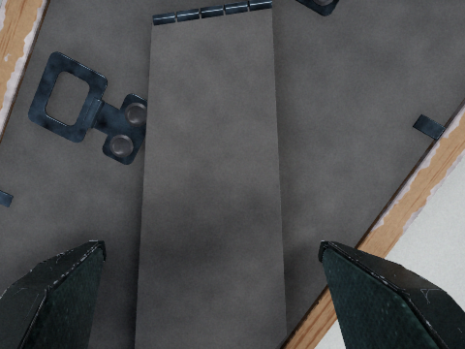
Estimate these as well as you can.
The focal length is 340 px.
Operator: Sideways, where's the spot at pixel [370, 19] compared to the fingertips?
[a] left: 3.7 cm [b] right: 3.7 cm
Robot: b
Operator: Sideways, where's the spot at pixel [456, 55] compared to the fingertips?
[a] right: 6.0 cm [b] left: 6.0 cm
Robot: a
Operator: Sideways, where's the spot at pixel [272, 161] compared to the fingertips?
Robot: Right: 1.5 cm.
Operator: Up or down, going by the wrist camera, to point the end effector at the spot at pixel [272, 161]?
[a] up [b] down
Robot: a
Operator: What forward distance along the approach axis separates the fingertips from the spot at pixel [272, 161]?
Robot: 1.1 cm.
